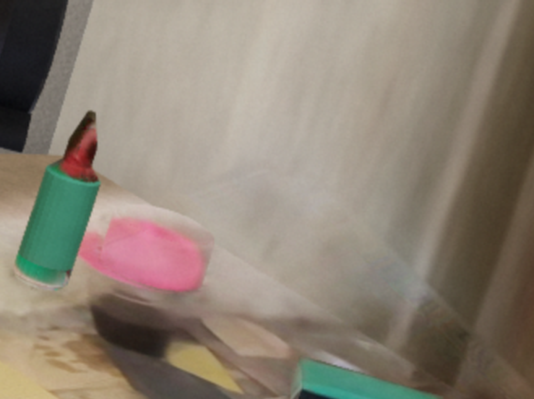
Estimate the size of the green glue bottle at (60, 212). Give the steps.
Physical span ≈ 11.7 cm
Edge pixels: (36, 286), (86, 138)
Span in pixels = √((86 - 36)² + (286 - 138)²) = 156 px
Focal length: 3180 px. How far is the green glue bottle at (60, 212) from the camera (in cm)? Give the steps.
Depth = focal length · physical span / span in pixels = 3180 · 11.7 / 156 = 238.5 cm
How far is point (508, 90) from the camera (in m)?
2.420
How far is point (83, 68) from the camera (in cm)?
274.2
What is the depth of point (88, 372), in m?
2.219
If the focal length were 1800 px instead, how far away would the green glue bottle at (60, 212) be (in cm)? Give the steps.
Depth = focal length · physical span / span in pixels = 1800 · 11.7 / 156 = 135.0 cm
